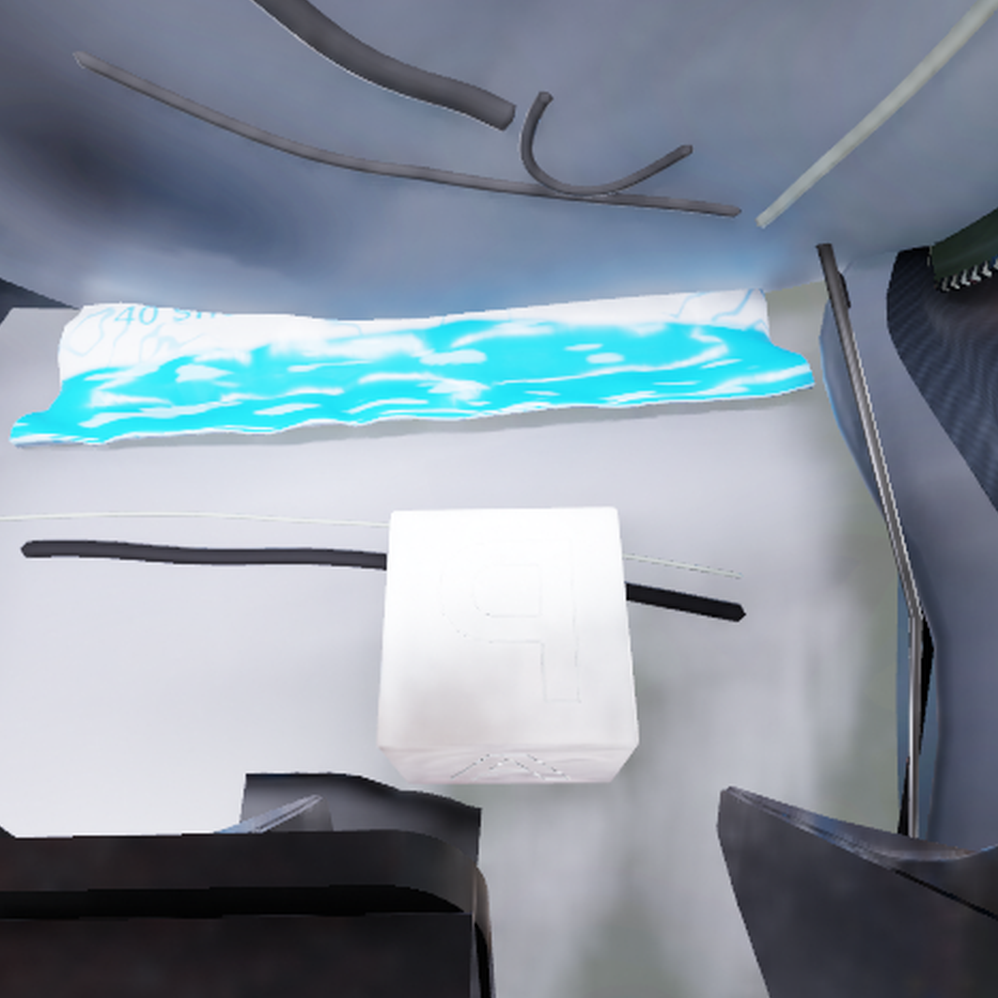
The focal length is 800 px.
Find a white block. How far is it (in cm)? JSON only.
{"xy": [492, 642], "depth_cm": 16.8}
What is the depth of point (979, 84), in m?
0.12
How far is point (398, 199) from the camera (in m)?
0.18
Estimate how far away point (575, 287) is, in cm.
21.3
